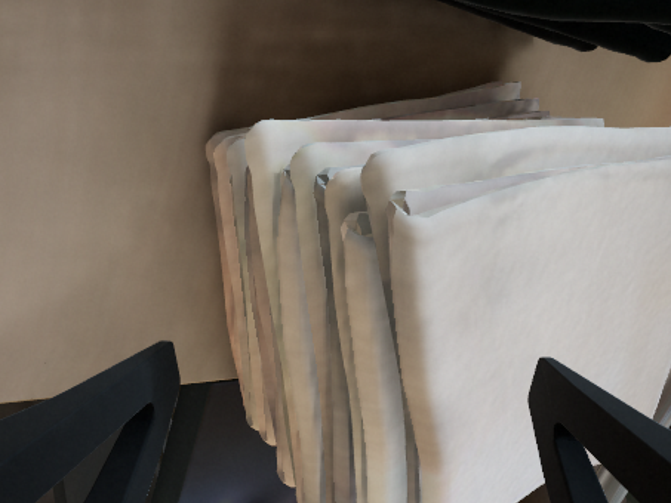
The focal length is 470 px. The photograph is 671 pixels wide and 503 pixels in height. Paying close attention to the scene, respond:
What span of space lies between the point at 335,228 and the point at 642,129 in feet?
0.402

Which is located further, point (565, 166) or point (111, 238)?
point (111, 238)

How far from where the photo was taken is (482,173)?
0.116m

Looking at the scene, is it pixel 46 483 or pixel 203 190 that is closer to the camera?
pixel 46 483

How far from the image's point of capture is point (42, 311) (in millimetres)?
184

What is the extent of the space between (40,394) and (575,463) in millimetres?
200

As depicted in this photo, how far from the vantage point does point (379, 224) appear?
0.100 m

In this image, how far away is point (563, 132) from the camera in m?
0.136

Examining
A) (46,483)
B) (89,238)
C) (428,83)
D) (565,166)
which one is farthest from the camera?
(428,83)

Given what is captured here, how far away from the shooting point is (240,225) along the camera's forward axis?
0.184m

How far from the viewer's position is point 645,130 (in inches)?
6.41

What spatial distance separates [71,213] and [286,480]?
0.140 meters

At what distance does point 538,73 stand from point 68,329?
0.286 m

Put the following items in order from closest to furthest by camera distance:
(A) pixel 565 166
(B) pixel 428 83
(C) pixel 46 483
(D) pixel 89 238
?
1. (C) pixel 46 483
2. (A) pixel 565 166
3. (D) pixel 89 238
4. (B) pixel 428 83

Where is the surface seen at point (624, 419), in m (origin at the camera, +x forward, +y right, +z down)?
(0.079, 0.048, 0.028)

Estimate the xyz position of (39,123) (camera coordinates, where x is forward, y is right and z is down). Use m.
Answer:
(0.158, -0.099, -0.043)

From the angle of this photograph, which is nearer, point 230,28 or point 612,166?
point 612,166

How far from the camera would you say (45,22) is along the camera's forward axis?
148mm

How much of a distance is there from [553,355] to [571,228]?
0.042m

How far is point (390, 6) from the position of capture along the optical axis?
21.2 centimetres

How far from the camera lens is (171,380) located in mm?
113

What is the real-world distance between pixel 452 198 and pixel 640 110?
35.7 cm

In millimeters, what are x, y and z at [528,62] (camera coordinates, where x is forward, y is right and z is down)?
(278, 113, -111)
